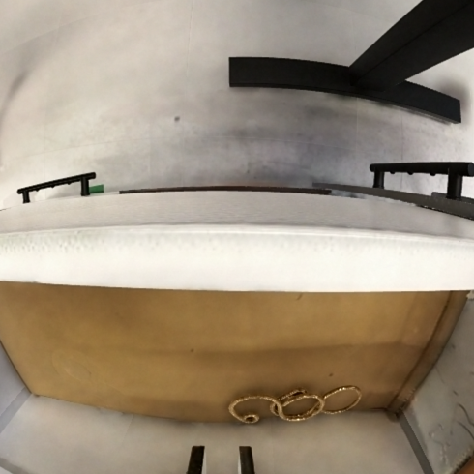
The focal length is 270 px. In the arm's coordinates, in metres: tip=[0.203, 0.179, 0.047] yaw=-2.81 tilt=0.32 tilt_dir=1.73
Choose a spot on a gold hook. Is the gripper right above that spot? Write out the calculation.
Gold hook: at (296, 397)
Where the gripper would land: (227, 398)
Gap right in the image ≈ 0.048 m
Gap up in the image ≈ 0.004 m
Image right, in the arm's axes = (cos(yaw), sin(yaw)) = (cos(-2.81), sin(-2.81)) = (-0.946, -0.326)
Image up, in the arm's axes = (-sin(yaw), cos(yaw)) = (0.326, -0.946)
Move = gap right × image right + gap up × image up = 0.048 × (-0.946, -0.326) + 0.004 × (0.326, -0.946) = (-0.044, -0.019) m
Goal = tip + move = (0.203, 0.179) + (-0.044, -0.019) = (0.159, 0.160) m
Distance to move = √((-0.044)² + (-0.019)²) = 0.048 m
Lined up (within 0.02 m)? 0.048 ≥ 0.02, so no
